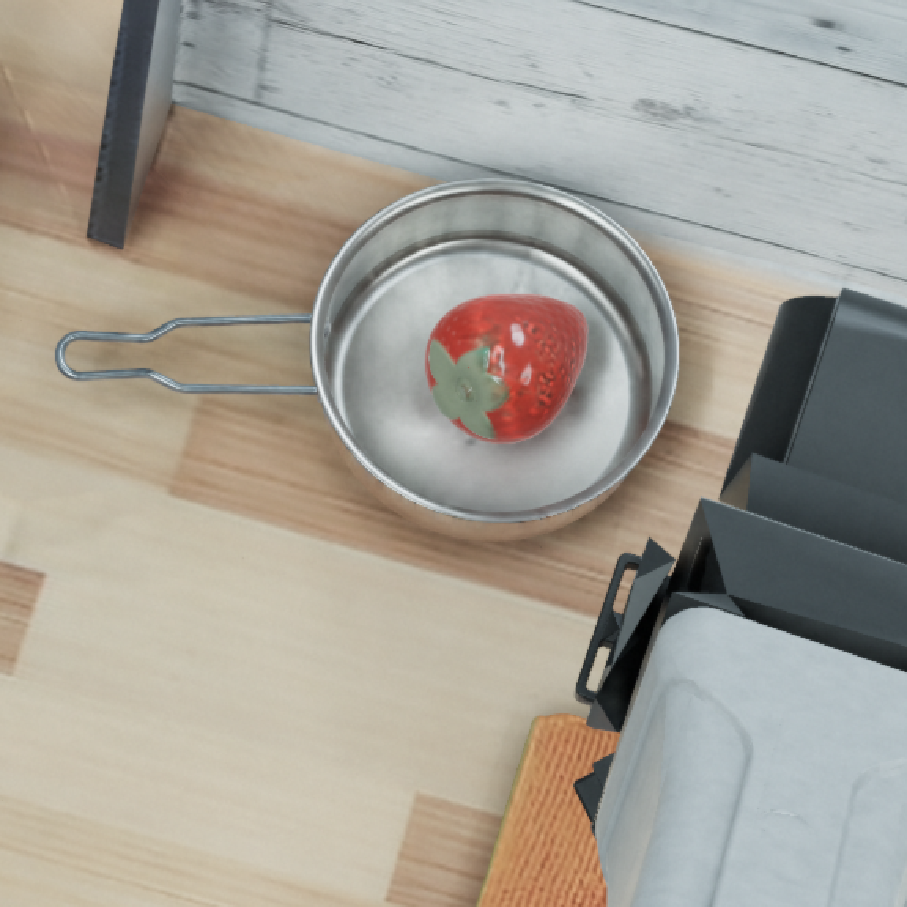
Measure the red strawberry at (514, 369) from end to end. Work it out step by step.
True size ≈ 4.1 cm
Edge pixels: (425, 369), (580, 369)
Size in pixels = 580 - 425 = 155 px
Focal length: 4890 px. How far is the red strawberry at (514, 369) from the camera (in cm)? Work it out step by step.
Distance from the camera = focal length · true size / size in pixels = 4890 · 4.1 / 155 = 129.3 cm
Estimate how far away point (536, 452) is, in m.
1.303
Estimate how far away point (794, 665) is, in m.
0.943
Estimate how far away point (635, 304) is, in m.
1.311
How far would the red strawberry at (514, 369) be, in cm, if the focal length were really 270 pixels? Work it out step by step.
Distance from the camera = focal length · true size / size in pixels = 270 · 4.1 / 155 = 7.1 cm
